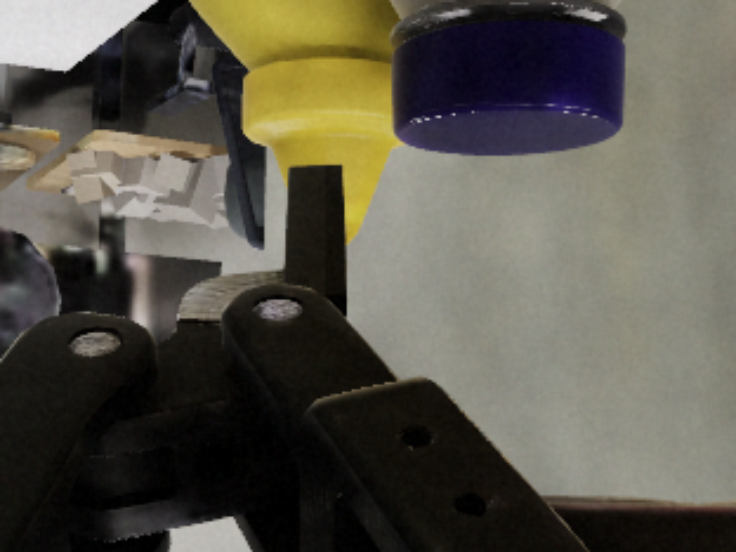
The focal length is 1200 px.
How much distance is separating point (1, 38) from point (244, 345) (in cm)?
98.3

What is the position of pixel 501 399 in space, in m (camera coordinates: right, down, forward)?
(0.036, 0.034, 0.329)

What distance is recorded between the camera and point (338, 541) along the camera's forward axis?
10.1cm

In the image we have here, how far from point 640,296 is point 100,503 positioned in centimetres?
17.3

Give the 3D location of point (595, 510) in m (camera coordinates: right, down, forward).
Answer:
(0.018, 0.019, 0.099)

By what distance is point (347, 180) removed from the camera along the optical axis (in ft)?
0.813

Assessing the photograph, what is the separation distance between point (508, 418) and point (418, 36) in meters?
0.147

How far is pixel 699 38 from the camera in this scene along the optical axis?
0.253 meters

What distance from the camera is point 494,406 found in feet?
1.092

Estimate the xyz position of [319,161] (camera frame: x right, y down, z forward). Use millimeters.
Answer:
(-10, -23, 246)

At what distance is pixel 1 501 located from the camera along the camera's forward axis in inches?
3.71

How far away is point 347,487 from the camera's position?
9.5cm

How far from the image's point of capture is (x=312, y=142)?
24.6cm

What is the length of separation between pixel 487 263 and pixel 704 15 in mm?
108

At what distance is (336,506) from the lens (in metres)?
0.099

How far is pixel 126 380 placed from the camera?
0.364ft
